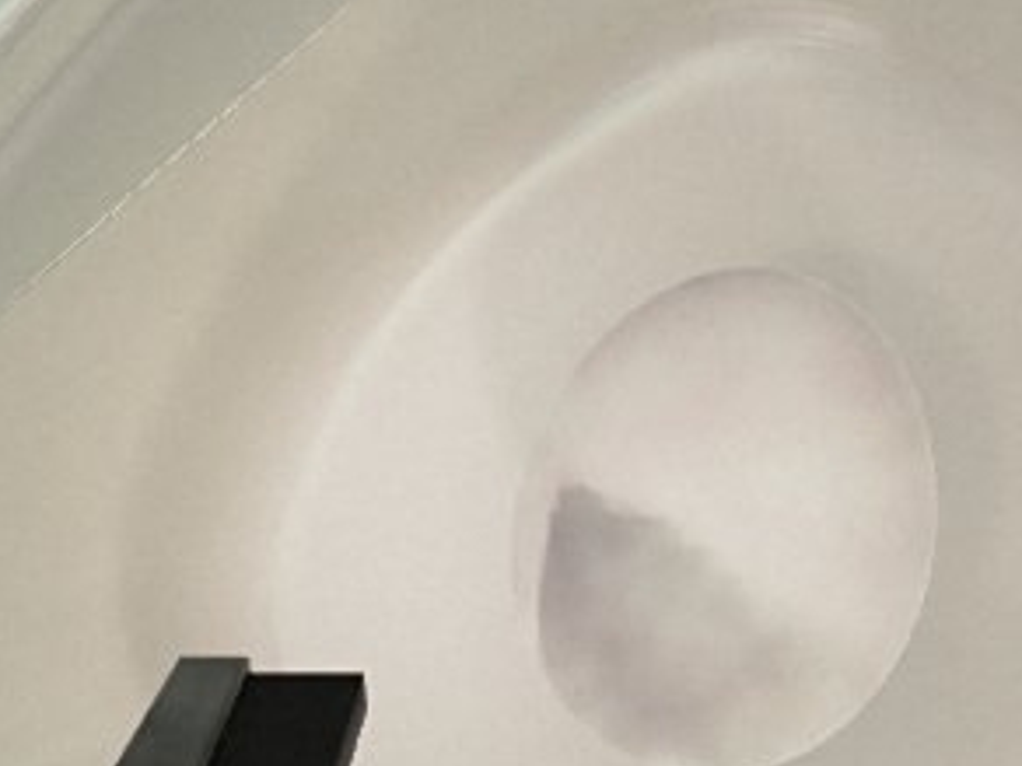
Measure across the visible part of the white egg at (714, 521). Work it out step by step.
Actual size ≈ 4.0 cm
Edges: (511, 521), (937, 521)
Size in pixels = 937 - 511 = 426 px
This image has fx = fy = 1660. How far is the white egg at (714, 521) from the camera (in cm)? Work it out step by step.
Distance = focal length × actual size / size in pixels = 1660 × 4.0 / 426 = 15.6 cm
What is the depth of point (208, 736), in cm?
9.8
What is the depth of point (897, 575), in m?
0.15
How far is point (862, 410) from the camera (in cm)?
15.4
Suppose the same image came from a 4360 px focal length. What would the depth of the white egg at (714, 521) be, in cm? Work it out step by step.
Distance = focal length × actual size / size in pixels = 4360 × 4.0 / 426 = 40.9 cm
